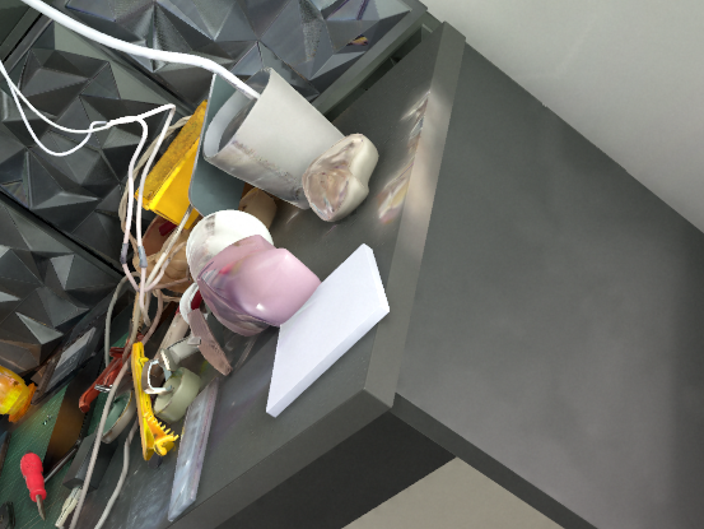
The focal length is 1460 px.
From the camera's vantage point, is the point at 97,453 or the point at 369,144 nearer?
the point at 369,144

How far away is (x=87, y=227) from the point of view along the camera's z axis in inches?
61.10

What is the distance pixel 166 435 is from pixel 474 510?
694 millimetres

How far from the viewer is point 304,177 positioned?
47.35 inches

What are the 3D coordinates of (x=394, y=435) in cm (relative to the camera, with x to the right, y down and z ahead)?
(4.6, 18.8, 160.9)

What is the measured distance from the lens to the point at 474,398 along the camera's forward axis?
1030 mm

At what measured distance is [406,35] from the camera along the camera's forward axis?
130.7cm

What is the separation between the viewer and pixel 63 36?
54.02 inches

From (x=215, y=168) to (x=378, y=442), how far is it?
0.47 metres

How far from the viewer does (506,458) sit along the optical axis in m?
1.02

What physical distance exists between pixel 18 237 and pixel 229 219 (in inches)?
16.60

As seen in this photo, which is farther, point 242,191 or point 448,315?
point 242,191

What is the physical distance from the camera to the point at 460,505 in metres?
1.80

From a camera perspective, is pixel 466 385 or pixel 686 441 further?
pixel 686 441

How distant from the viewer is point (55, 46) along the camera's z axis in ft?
4.50

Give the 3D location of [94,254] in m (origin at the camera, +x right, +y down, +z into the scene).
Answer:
(-0.280, -0.011, 1.588)

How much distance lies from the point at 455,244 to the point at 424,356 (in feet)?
0.41
